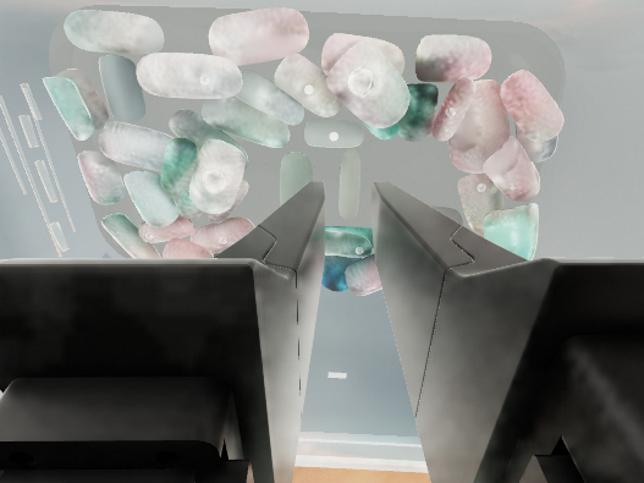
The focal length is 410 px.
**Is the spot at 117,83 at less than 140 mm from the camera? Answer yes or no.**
Yes.

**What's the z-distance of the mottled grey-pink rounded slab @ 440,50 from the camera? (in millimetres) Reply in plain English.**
Looking through the camera, the mottled grey-pink rounded slab @ 440,50 is about 96 mm away.

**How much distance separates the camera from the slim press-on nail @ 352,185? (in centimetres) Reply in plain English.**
Seen from the camera, the slim press-on nail @ 352,185 lies at a depth of 11.7 cm.

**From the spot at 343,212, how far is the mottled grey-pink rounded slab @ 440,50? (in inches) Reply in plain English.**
From the spot at 343,212 to the mottled grey-pink rounded slab @ 440,50 it is 2.0 in.

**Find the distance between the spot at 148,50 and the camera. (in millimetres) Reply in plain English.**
In this image, the depth of the spot at 148,50 is roughly 101 mm.

